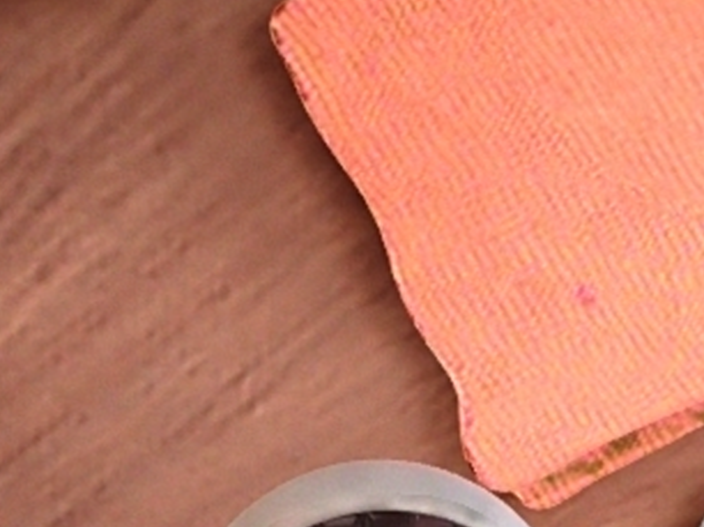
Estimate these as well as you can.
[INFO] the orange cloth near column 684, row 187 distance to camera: 16.0 cm
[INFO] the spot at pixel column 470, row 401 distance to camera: 16.5 cm
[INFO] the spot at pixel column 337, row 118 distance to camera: 16.0 cm
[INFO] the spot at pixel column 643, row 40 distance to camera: 15.8 cm
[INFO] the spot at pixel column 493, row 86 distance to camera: 15.9 cm
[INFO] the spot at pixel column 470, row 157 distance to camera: 16.1 cm
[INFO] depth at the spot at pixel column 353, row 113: 16.0 cm
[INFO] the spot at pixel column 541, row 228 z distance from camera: 16.2 cm
